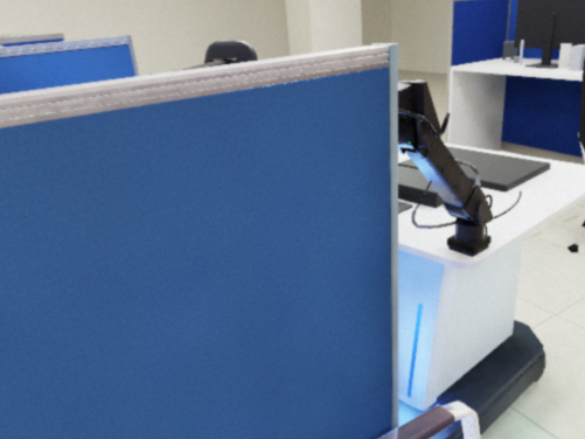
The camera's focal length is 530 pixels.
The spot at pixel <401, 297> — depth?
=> It's about 144.6cm away.
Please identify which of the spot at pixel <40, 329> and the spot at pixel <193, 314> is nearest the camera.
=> That would be the spot at pixel <40, 329>.
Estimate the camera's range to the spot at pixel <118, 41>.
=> 165.0cm.
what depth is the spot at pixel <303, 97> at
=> Looks like 61.3cm.
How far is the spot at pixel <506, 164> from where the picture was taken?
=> About 160.2cm from the camera.
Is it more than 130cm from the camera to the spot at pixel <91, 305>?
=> no
